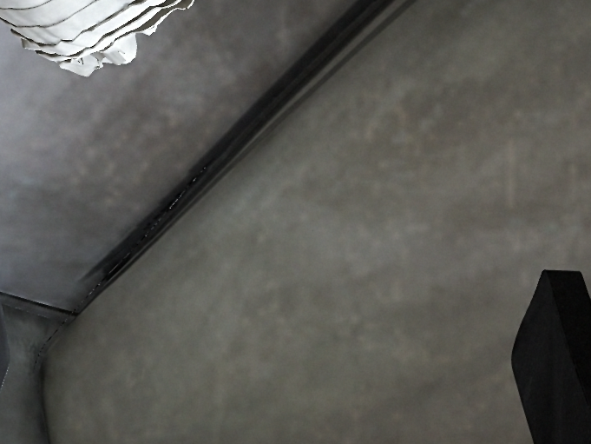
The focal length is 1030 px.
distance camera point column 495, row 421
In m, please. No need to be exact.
0.46 m
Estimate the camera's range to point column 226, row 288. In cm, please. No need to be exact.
57 cm
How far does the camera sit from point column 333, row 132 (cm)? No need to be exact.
55 cm
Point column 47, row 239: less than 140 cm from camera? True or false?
True
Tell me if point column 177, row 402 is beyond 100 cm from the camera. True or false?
False
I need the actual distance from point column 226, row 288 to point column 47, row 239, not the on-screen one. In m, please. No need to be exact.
0.15 m
